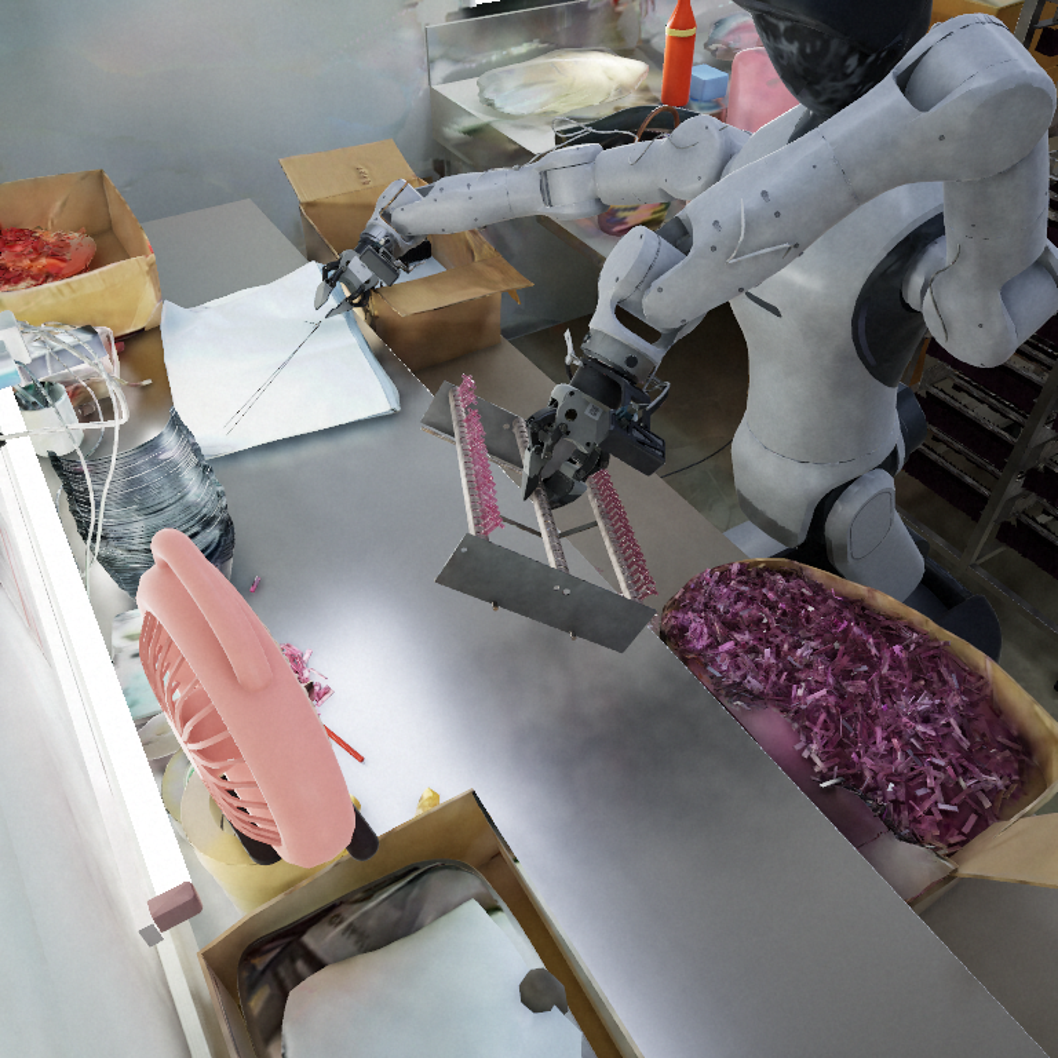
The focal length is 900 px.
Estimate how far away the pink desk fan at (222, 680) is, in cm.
59.1
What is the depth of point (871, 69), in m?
0.95
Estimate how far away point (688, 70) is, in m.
2.36
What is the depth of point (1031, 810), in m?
0.95
